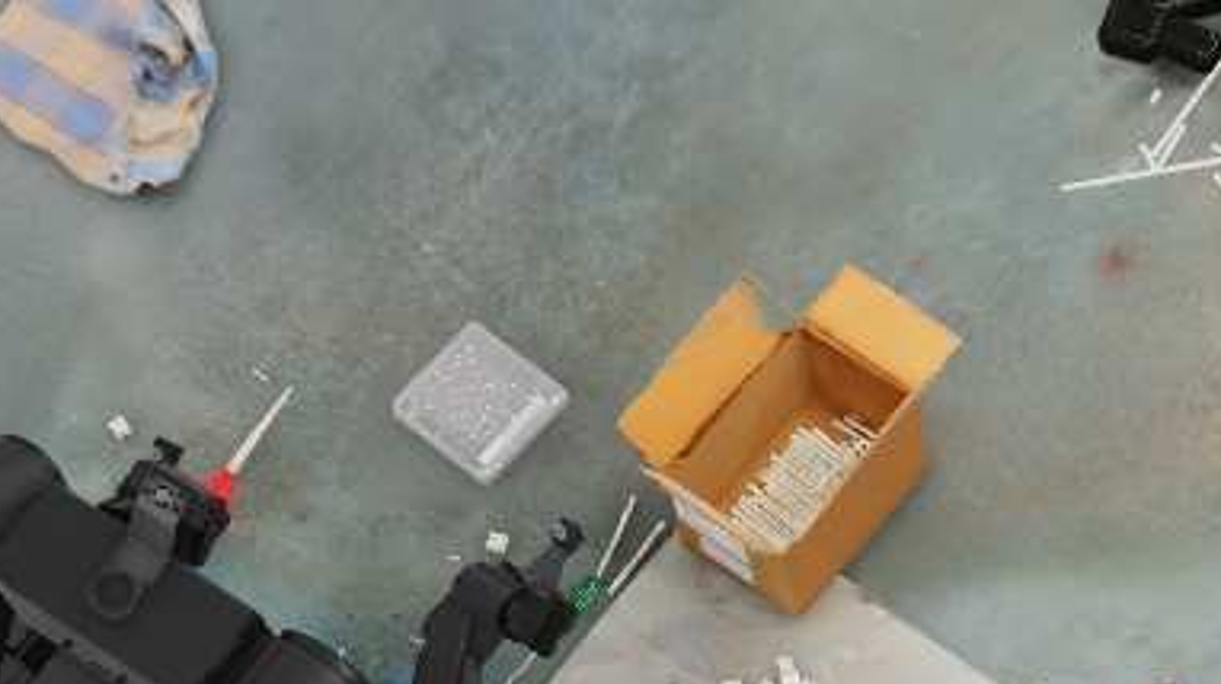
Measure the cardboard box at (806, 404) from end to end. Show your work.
True size ~ 35.5 cm
Endpoints: (687, 547), (898, 294)
Size in pixels = sqrt((898 - 687)**2 + (547 - 294)**2) = 329 px
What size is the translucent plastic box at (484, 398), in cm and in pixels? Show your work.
True size ~ 14.3 cm
Endpoints: (437, 450), (522, 358)
Size in pixels = sqrt((522 - 437)**2 + (450 - 358)**2) = 125 px
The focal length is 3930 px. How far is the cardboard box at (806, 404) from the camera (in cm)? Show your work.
Distance from the camera = focal length * true size / size in pixels = 3930 * 35.5 / 329 = 424.1 cm
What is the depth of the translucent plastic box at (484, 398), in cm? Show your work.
Distance from the camera = focal length * true size / size in pixels = 3930 * 14.3 / 125 = 449.6 cm
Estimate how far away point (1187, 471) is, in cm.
423.1
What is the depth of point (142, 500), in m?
3.68
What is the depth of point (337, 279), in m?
4.52
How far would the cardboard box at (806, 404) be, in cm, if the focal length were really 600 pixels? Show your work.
Distance from the camera = focal length * true size / size in pixels = 600 * 35.5 / 329 = 64.7 cm
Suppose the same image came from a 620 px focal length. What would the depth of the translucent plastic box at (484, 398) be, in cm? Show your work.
Distance from the camera = focal length * true size / size in pixels = 620 * 14.3 / 125 = 70.9 cm
